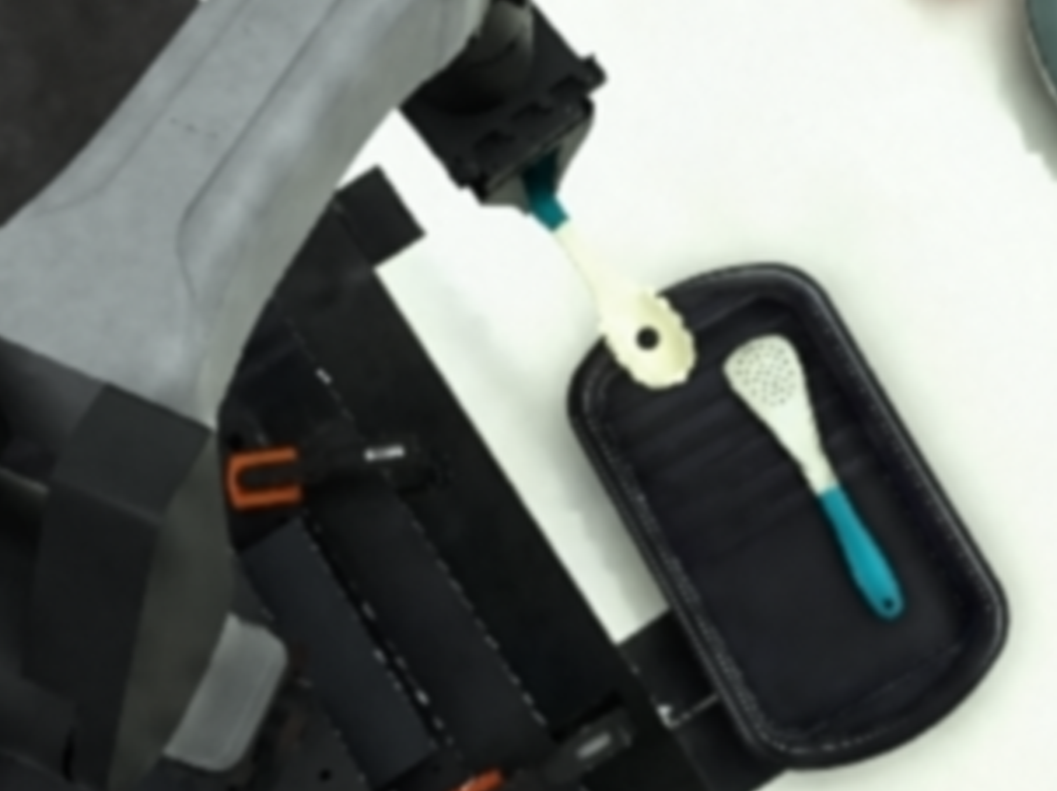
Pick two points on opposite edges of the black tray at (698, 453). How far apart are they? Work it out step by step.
Real size ≈ 25.8 cm
Opposite edges: (666, 287), (913, 739)
Size in pixels = √((913 − 666)² + (739 − 287)²) = 515 px
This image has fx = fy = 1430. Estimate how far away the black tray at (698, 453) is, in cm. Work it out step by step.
Distance = focal length × real size / size in pixels = 1430 × 25.8 / 515 = 71.6 cm
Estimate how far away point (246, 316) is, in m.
0.368
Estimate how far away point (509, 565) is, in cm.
151.7
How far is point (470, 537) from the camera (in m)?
1.522
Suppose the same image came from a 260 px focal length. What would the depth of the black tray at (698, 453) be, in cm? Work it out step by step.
Distance = focal length × real size / size in pixels = 260 × 25.8 / 515 = 13.0 cm
